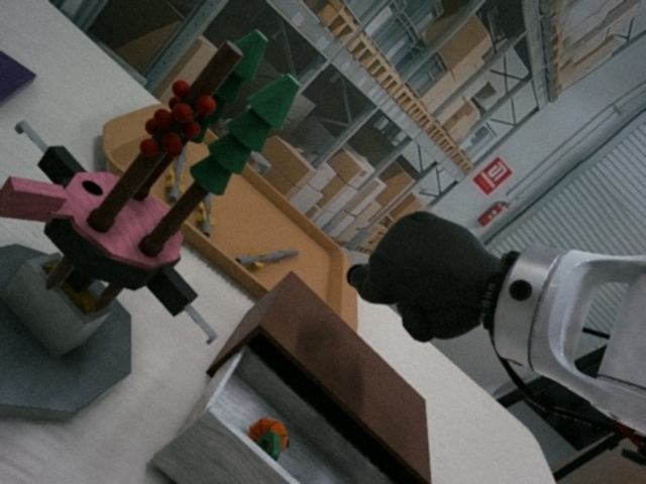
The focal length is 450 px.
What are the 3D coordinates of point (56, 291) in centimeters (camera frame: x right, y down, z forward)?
(-17.7, 3.3, 29.8)

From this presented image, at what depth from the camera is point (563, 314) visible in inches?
10.09

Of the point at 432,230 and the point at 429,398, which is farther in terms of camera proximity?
the point at 429,398

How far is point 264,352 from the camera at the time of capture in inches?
19.42

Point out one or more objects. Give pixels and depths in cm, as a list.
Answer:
- berry stem (121, 193): 24.4 cm
- dead stem (179, 165): 61.9 cm
- fir stem (258, 122): 23.5 cm

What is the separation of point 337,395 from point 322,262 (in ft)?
1.304

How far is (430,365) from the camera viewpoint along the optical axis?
2.772ft

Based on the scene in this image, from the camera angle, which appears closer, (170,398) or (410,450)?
(170,398)

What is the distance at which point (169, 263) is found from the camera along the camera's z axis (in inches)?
11.34

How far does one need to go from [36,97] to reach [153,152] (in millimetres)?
400

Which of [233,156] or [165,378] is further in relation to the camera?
[165,378]

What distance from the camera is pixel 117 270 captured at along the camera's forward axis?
261 millimetres

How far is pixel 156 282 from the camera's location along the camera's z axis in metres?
0.284

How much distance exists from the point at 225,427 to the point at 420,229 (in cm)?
20.2

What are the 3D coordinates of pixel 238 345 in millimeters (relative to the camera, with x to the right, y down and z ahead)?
(-76, 93, 405)

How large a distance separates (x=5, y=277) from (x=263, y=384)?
229mm

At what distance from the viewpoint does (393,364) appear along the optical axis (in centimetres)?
73.2

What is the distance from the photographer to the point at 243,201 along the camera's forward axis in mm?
726
